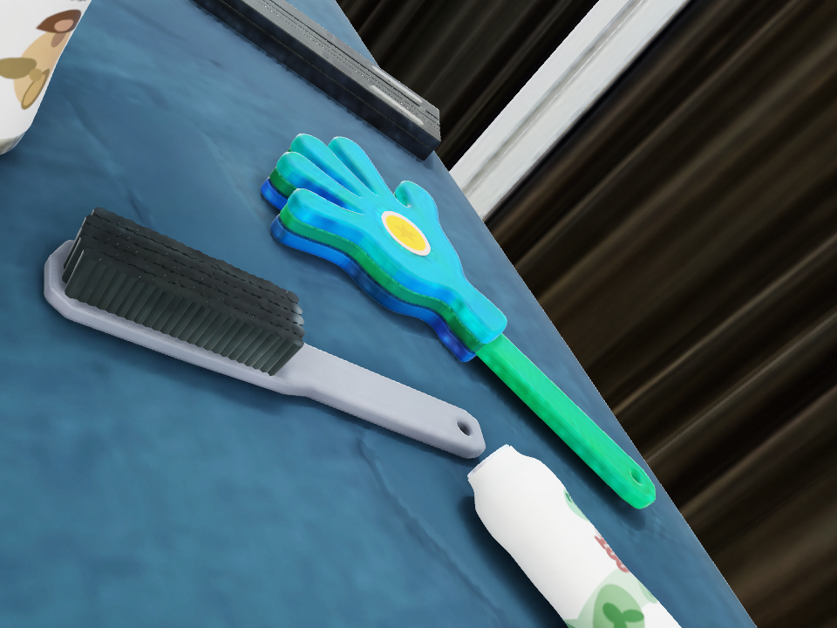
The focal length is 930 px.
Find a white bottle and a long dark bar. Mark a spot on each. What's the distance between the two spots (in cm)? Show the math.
White bottle: at (545, 511), depth ≈ 36.7 cm
Long dark bar: at (403, 124), depth ≈ 64.0 cm
Offset in the image plane ≈ 21.2 cm
Depth offset = 64.0 - 36.7 = 27.3 cm
Straight-line distance = √(offset in the image plane² + depth offset²) = √(21.2² + 27.3²) = 34.6 cm
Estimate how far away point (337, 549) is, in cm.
33.1
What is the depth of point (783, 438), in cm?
78.0
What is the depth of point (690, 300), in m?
0.799
